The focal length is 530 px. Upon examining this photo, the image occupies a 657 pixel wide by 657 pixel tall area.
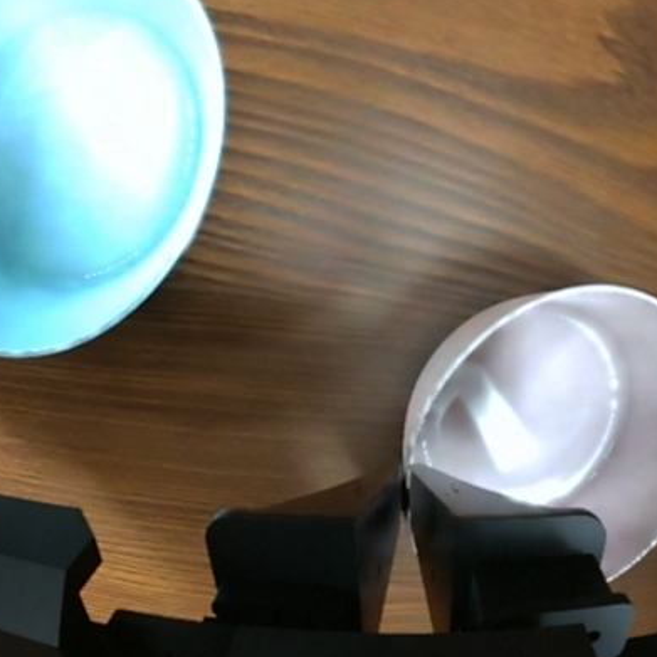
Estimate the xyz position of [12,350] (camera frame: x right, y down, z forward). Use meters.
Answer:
(-0.089, 0.005, 0.131)

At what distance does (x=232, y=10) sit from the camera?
0.159m

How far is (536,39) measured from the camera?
0.167m

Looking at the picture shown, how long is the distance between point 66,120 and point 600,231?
20.0 centimetres

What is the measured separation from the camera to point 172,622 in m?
0.079

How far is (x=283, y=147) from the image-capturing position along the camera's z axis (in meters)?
0.171

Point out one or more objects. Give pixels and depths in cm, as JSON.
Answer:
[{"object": "light blue bowl", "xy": [46, 222], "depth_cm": 16.6}]

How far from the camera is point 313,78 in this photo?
0.166 meters

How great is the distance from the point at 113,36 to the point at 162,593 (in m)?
0.219

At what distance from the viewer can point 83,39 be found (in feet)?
0.501

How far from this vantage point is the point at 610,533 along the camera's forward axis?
0.180m

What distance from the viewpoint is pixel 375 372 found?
191 mm

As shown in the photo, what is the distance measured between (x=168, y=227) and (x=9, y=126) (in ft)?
0.241

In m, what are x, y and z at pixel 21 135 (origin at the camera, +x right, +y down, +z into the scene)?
(-0.110, -0.067, 0.158)

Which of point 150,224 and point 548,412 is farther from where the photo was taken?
point 548,412

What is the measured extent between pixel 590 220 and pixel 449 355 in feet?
0.284

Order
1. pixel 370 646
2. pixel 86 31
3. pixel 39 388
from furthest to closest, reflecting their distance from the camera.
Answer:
pixel 39 388
pixel 86 31
pixel 370 646

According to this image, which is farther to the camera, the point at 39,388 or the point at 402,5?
the point at 39,388
